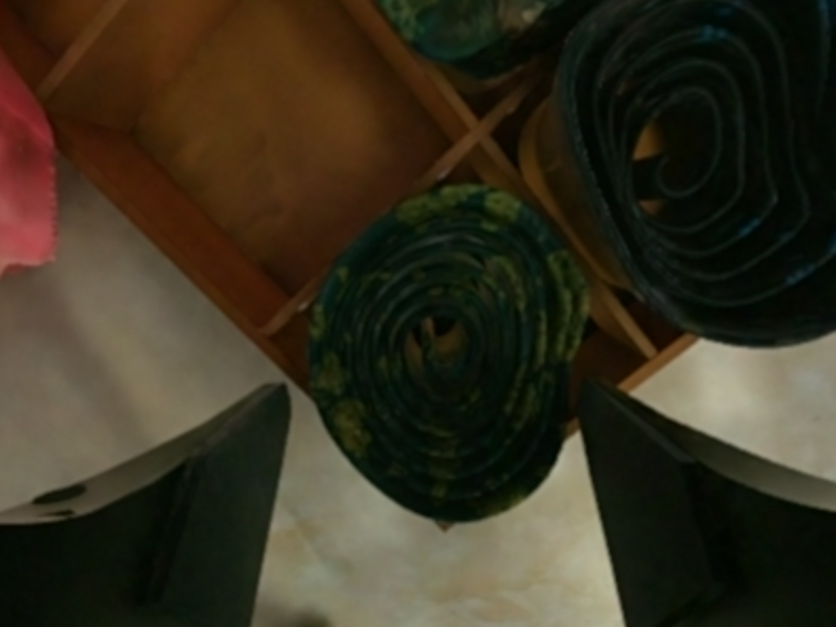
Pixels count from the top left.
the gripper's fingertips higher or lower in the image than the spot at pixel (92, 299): Lower.
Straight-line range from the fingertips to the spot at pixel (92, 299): 5.8 inches.
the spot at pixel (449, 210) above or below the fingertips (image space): Above.
